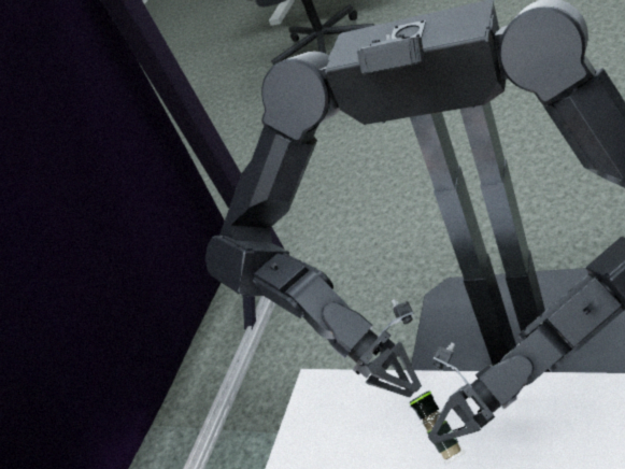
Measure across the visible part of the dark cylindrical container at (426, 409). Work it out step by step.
Actual size ≈ 5.0 cm
Edges: (418, 396), (435, 423)
Size in pixels = √((435 - 418)² + (423 - 396)²) = 32 px
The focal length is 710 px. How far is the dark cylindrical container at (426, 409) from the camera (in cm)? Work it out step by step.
Distance = focal length · actual size / size in pixels = 710 · 5.0 / 32 = 110.9 cm
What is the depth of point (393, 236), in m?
2.70
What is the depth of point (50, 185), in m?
1.94
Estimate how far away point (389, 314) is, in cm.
242.3
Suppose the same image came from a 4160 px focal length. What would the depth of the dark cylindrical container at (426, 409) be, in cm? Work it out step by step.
Distance = focal length · actual size / size in pixels = 4160 · 5.0 / 32 = 650.0 cm
